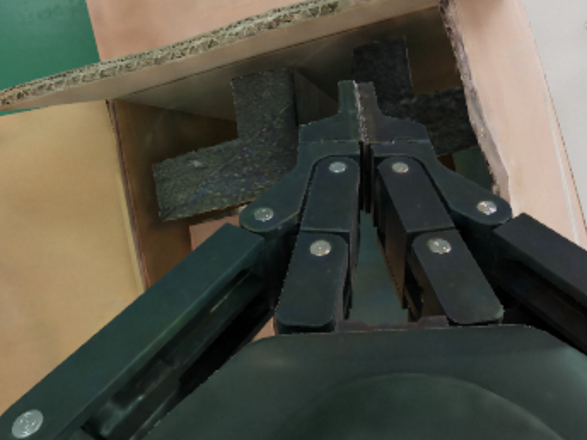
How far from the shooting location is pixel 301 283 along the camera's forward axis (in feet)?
0.31

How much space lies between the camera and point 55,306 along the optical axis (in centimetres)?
37.7

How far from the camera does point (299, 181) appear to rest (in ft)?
0.39

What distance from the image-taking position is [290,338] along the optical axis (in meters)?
0.08

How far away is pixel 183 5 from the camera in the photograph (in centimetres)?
91.6

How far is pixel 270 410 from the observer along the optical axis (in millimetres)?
74

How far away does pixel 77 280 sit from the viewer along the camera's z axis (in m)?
0.37

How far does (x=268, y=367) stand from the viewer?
0.08 metres

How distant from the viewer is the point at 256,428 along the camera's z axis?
7.2cm
